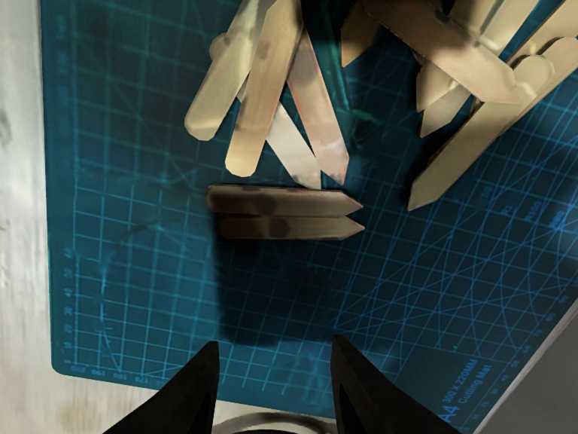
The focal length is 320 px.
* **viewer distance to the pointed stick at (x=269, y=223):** 4.8 inches
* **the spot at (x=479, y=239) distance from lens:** 5.1 inches
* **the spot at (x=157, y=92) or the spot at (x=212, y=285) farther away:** the spot at (x=212, y=285)
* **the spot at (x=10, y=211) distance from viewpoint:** 4.9 inches
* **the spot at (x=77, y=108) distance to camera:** 4.2 inches
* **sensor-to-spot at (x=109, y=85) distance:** 4.1 inches
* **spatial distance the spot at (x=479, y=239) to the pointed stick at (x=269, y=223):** 3.4 inches
